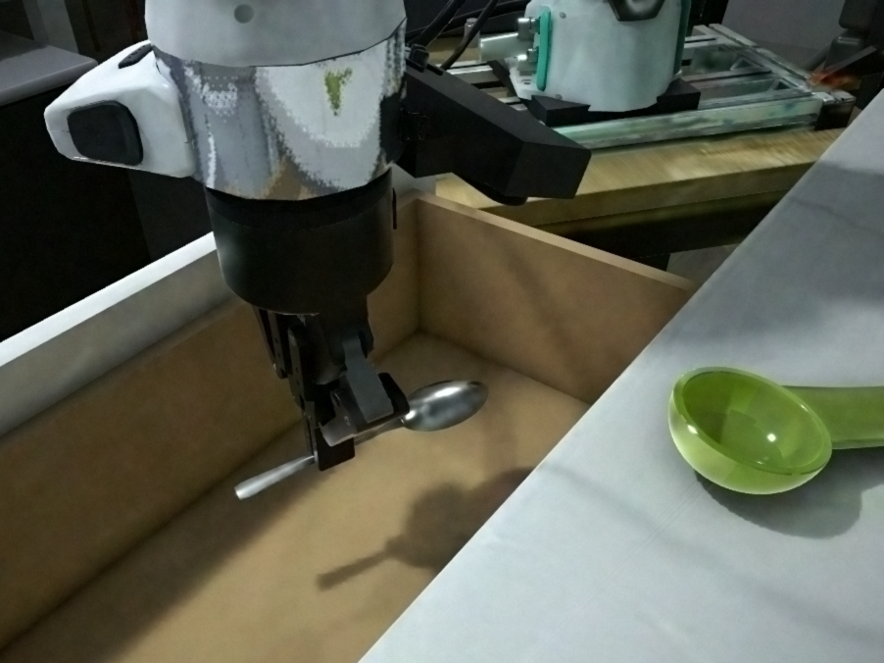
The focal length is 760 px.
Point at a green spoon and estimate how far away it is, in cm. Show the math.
Location: (770, 444)
Edges: (668, 422), (873, 446)
Span in pixels = √((873 - 668)² + (446 - 422)²) = 206 px
Physical span ≈ 5.6 cm
Depth = focal length · physical span / span in pixels = 760 · 5.6 / 206 = 20.7 cm
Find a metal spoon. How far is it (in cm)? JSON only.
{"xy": [451, 405], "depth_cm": 43.2}
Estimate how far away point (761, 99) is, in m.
0.816
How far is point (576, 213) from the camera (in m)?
0.749
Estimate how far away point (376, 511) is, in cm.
47.7
